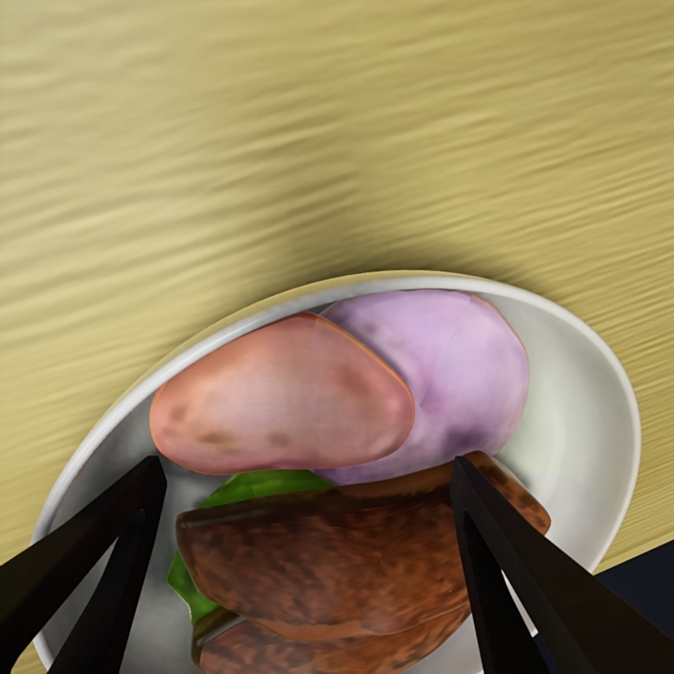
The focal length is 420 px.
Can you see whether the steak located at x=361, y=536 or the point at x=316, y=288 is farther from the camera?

The steak located at x=361, y=536.

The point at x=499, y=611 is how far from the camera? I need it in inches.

About 4.2 in.

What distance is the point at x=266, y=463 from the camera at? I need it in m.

About 0.131 m.

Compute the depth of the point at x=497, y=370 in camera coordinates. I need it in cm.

About 13.7 cm.

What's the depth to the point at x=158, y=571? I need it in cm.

About 15.3 cm.

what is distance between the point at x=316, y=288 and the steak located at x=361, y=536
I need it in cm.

About 10.0 cm.

